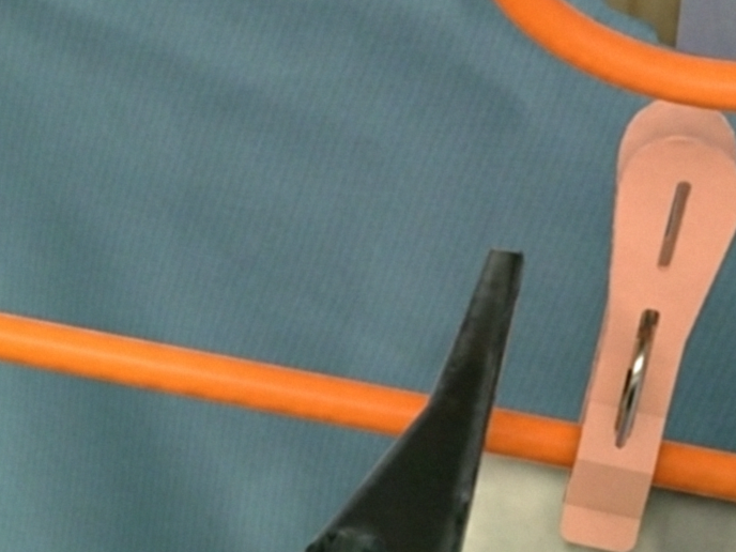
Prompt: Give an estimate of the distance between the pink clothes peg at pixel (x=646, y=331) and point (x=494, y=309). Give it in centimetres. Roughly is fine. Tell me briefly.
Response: Around 5 centimeters, point to point.

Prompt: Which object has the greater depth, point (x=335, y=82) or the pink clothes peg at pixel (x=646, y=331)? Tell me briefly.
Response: Looks like point (x=335, y=82).

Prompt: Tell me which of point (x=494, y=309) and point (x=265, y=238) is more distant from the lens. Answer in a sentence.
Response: My answer is point (x=265, y=238).

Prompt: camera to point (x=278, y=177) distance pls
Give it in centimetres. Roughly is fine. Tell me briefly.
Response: 54 centimeters, roughly.

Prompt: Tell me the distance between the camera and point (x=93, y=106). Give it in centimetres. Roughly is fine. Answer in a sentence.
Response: The depth is 56 centimeters.

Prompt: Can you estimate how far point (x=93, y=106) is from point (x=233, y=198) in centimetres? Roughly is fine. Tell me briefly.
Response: About 3 centimeters.

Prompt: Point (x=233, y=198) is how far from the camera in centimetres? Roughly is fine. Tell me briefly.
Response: Depth: 55 centimeters.

